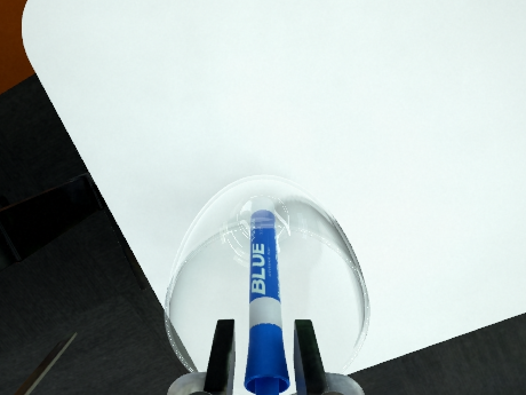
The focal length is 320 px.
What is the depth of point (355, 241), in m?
0.244
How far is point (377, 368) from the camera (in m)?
1.039
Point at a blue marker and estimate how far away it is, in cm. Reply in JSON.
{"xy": [267, 305], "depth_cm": 15.4}
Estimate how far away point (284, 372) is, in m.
0.131
